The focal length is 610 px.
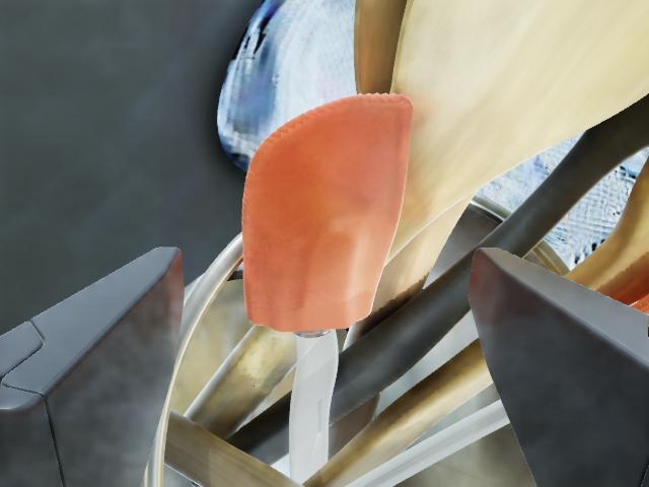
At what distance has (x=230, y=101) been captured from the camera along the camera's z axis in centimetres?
30.6

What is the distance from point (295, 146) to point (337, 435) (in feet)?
0.601

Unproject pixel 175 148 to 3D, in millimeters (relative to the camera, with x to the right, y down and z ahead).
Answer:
(-74, -47, 304)

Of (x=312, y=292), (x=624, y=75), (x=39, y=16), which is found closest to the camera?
(x=624, y=75)

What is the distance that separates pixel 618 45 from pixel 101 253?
0.768 feet

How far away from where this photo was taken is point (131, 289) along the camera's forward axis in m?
0.085

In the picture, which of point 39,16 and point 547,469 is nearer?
point 547,469

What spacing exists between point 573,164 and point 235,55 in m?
0.203

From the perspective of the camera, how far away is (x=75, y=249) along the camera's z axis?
0.278 meters

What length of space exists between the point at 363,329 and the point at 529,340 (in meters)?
0.115

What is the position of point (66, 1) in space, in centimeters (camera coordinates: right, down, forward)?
(-12.4, -11.6, 29.5)

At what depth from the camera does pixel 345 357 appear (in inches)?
8.02

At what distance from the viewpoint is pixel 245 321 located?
0.301 m

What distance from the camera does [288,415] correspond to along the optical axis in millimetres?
222

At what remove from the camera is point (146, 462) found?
8.9 cm

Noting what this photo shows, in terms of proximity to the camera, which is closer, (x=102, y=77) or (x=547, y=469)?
(x=547, y=469)

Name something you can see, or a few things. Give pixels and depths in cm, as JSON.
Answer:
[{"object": "red orange spatula", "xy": [310, 172], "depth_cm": 11.9}]

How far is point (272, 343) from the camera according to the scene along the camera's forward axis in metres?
0.195
